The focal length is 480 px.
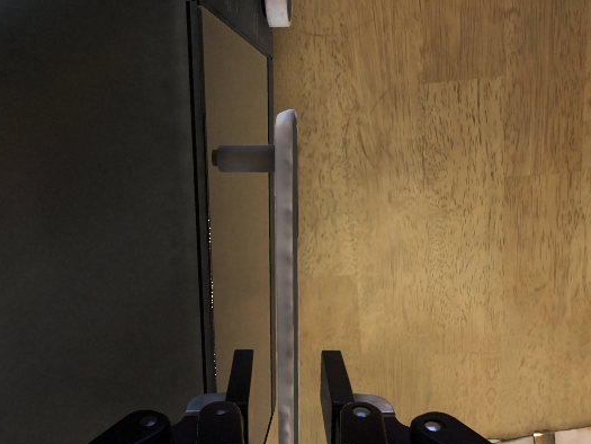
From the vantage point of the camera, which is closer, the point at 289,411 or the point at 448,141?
the point at 289,411

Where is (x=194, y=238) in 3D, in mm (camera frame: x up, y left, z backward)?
(-7, 43, -203)

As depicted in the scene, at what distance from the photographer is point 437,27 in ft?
1.268

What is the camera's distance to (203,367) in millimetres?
215

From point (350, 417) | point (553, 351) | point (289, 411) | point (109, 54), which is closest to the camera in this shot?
point (350, 417)

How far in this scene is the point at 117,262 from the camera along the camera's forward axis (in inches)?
8.05

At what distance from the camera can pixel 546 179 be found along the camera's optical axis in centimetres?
41.2

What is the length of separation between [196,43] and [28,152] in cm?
8.2

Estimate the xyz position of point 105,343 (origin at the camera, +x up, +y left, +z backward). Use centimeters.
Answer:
(-5.4, 8.5, -21.1)

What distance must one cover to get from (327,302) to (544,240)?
0.634 feet

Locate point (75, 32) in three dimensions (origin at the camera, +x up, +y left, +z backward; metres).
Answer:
(0.074, 0.086, -0.187)

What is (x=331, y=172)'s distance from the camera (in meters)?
0.405

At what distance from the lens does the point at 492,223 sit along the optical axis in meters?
0.417

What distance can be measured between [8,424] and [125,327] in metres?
0.076

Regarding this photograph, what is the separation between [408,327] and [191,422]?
1.075 feet

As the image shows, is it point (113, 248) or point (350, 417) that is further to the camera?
point (113, 248)

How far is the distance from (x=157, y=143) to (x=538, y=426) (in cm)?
44.5

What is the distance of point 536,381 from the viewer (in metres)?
0.446

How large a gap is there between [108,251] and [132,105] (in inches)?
2.45

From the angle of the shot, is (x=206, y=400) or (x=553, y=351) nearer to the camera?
(x=206, y=400)

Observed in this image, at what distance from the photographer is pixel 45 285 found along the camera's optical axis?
0.206m

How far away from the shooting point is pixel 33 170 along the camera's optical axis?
196 millimetres

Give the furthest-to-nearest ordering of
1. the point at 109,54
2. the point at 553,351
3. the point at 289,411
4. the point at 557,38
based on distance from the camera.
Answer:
the point at 553,351
the point at 557,38
the point at 289,411
the point at 109,54
